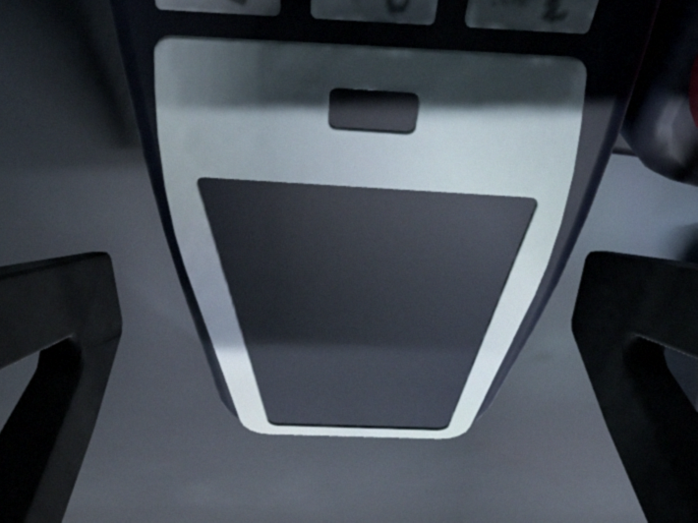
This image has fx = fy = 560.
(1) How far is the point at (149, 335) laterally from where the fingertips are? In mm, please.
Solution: Best guess: 46 mm to the left.
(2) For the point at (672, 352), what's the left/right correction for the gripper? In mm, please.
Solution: My estimate is 75 mm to the right.
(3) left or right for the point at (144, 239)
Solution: Looks like left.
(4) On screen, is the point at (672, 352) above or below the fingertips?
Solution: In the photo, the point at (672, 352) is below the fingertips.
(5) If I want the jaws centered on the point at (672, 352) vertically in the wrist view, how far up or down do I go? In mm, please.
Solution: Target offset 32 mm down.
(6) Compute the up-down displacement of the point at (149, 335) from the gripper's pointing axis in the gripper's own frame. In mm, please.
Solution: The point at (149, 335) is 34 mm down.
